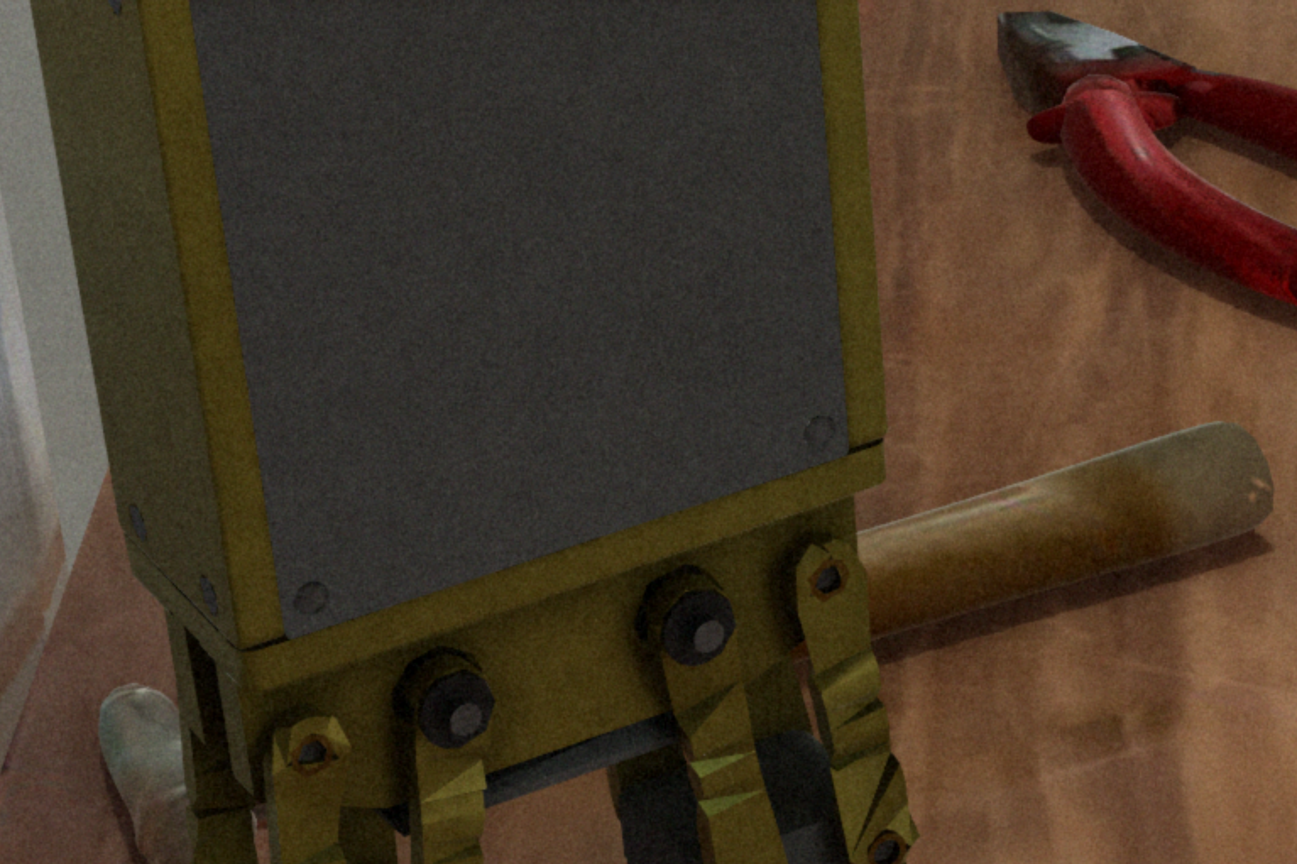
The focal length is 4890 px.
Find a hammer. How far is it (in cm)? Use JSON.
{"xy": [1006, 538], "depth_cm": 90.3}
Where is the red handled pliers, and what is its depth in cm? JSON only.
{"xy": [1110, 146], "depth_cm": 104.4}
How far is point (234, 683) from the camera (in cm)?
61.0
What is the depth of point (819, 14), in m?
0.590
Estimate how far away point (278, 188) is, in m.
0.568
